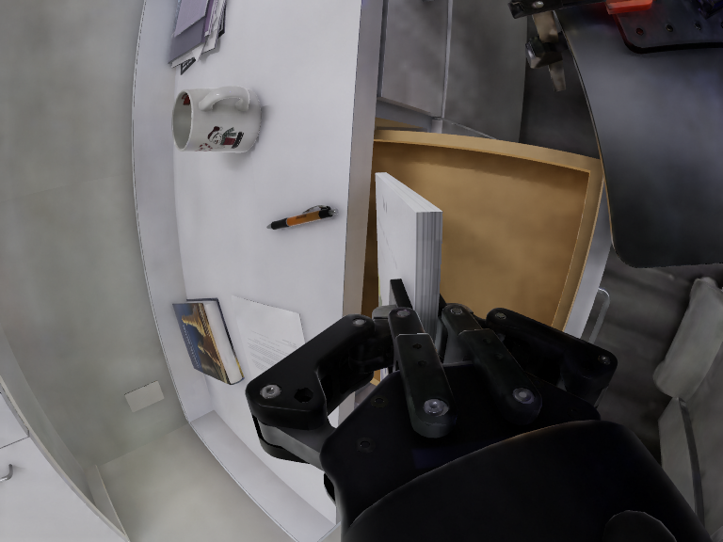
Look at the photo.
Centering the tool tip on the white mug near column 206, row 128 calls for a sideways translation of 21.2cm left.
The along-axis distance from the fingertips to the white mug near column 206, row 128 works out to 24.3cm.
